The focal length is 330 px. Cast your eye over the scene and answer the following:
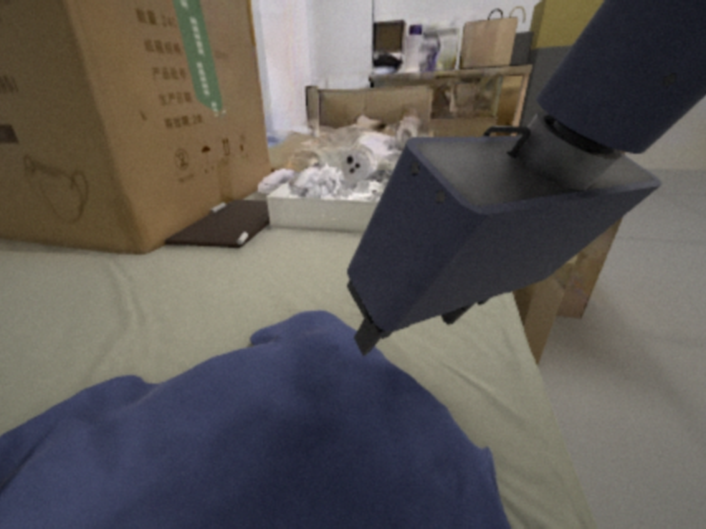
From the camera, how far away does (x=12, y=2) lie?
0.418 meters

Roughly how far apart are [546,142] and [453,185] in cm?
5.4

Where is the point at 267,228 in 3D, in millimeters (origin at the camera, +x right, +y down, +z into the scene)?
(-182, -74, 675)

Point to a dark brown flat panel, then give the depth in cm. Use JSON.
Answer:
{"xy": [245, 212], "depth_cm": 72.8}

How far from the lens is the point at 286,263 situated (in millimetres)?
534

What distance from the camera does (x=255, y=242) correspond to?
0.615m

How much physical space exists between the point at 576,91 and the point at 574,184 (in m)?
0.037

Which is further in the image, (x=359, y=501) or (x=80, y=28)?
(x=80, y=28)

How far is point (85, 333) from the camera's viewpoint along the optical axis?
1.227 ft

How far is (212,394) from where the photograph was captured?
26.6 cm

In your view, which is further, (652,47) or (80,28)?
(80,28)

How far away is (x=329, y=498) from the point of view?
211 mm

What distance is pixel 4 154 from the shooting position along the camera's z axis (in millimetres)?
543

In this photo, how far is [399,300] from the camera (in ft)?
0.507

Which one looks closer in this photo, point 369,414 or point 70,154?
point 369,414

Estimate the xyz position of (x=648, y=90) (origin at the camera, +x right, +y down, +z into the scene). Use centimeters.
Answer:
(9.6, -5.7, 11.6)

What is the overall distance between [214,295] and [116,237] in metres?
0.281

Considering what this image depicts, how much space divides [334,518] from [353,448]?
0.142 feet
